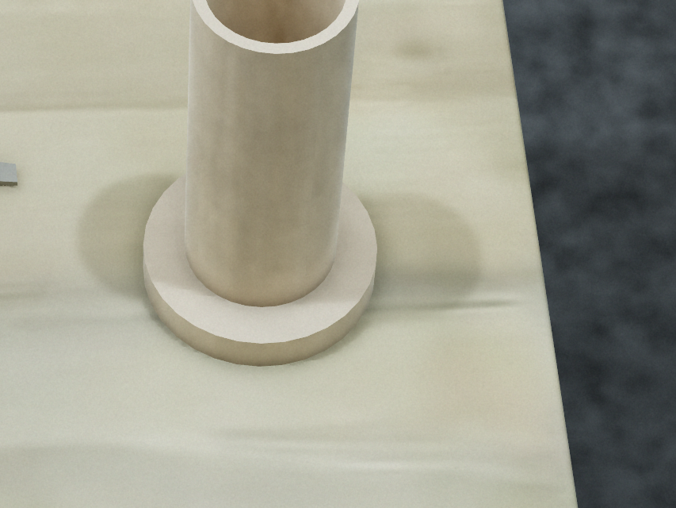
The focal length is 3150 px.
Find the distance between the wooden stand at pixel (278,124) and the camera.
Answer: 38.6 inches
The spot at pixel (372,419) closer than 26 inches to the lens? Write 1 for yes and 0 for no.
Answer: 0
Taking the spot at pixel (105,285) as the closer one, how much farther is the spot at pixel (669,49)?
Answer: 46.3 inches
What distance is the spot at pixel (116,322) from the camera at?
Answer: 42.2 inches
Range to the spot at pixel (105,408)?
Answer: 41.4 inches
Give the depth of the spot at pixel (411,474) relative to the camera.
Answer: 41.1 inches
what is distance of the spot at pixel (545,346) to the camera
Answer: 42.4 inches
